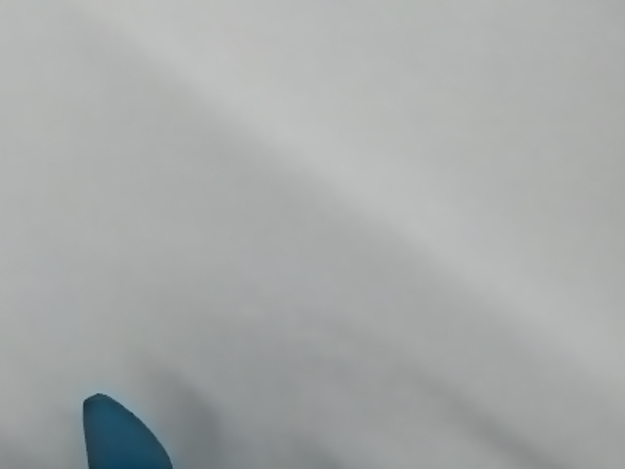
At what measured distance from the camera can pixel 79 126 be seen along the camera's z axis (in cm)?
28.7

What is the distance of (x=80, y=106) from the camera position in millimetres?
288

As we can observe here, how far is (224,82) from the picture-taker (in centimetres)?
29.5

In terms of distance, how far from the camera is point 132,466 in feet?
0.637

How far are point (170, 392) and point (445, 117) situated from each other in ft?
0.359

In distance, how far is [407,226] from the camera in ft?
0.959

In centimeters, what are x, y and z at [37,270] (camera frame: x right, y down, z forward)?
(-7.4, 1.0, 27.6)

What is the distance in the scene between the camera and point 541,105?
0.306 m

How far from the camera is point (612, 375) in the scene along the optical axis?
0.952 feet

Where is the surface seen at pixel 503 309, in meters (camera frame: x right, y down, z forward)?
(0.050, 0.019, 0.291)

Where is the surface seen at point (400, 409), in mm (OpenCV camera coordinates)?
(22, 45, 281)

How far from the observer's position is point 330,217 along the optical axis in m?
0.290

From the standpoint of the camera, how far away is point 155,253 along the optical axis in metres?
0.281
